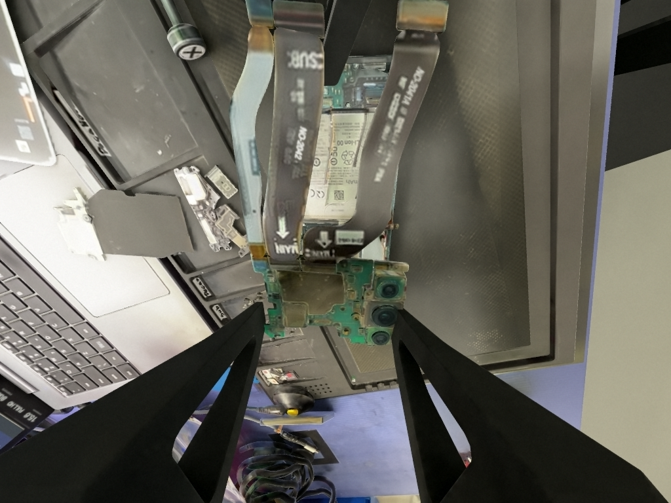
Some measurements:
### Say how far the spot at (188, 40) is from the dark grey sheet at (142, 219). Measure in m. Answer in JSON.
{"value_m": 0.122}

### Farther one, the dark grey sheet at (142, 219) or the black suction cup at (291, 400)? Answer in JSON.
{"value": "black suction cup"}

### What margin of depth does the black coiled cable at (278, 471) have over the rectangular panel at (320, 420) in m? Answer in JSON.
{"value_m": 0.040}

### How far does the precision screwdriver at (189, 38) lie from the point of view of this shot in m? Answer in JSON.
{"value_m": 0.117}

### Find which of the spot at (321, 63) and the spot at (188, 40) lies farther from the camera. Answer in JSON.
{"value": "spot at (188, 40)"}

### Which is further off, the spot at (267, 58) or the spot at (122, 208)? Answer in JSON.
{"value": "spot at (122, 208)"}

